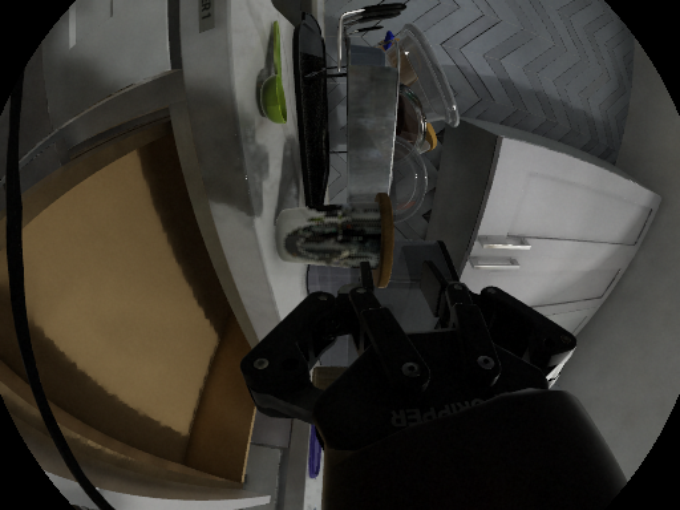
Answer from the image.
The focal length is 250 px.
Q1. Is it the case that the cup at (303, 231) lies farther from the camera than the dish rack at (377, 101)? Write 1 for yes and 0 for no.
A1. 0

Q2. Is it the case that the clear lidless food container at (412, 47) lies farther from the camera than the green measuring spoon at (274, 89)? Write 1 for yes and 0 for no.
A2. 1

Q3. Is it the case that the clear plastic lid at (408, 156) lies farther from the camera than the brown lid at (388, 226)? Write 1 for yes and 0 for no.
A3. 1

